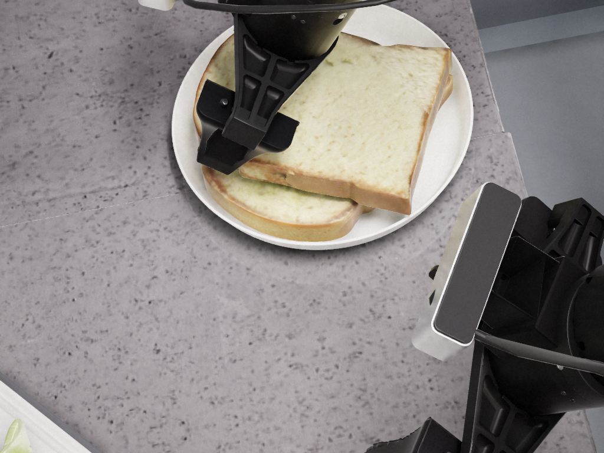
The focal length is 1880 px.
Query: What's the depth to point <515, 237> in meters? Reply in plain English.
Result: Approximately 0.790 m.
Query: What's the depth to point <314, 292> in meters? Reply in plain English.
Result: Approximately 1.077 m.
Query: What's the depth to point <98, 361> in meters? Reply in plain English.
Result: Approximately 1.067 m.
